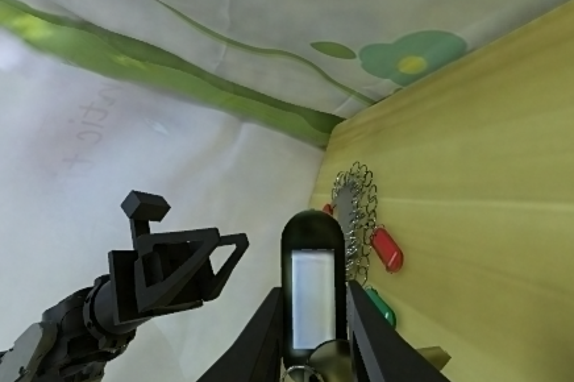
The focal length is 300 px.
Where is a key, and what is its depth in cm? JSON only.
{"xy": [319, 364], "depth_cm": 10.2}
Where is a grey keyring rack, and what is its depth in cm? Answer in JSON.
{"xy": [350, 196], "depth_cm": 41.6}
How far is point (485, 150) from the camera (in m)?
0.231
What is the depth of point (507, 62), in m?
0.240
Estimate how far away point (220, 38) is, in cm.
42.0
